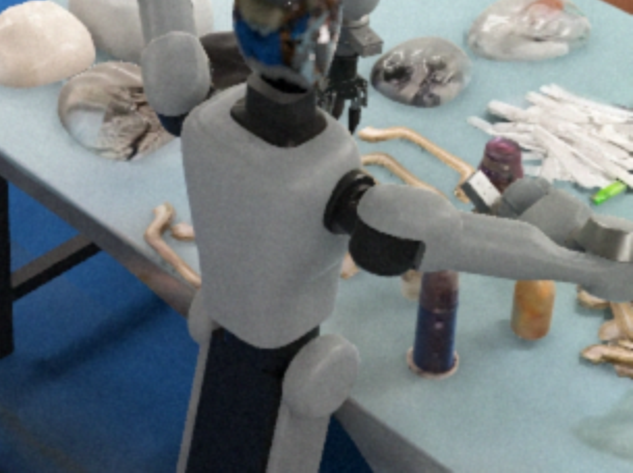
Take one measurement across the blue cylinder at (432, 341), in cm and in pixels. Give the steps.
Physical size ~ 6.8 cm
Edges: (413, 341), (453, 341)
Size in the image = 453 - 413 = 40 px
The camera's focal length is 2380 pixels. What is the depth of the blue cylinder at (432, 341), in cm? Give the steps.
Distance from the camera = focal length * physical size / size in the image = 2380 * 6.8 / 40 = 404.6 cm
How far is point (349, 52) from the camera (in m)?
4.074
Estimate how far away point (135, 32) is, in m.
4.696
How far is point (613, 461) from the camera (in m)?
3.837
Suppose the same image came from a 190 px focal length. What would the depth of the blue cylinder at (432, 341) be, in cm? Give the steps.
Distance from the camera = focal length * physical size / size in the image = 190 * 6.8 / 40 = 32.3 cm
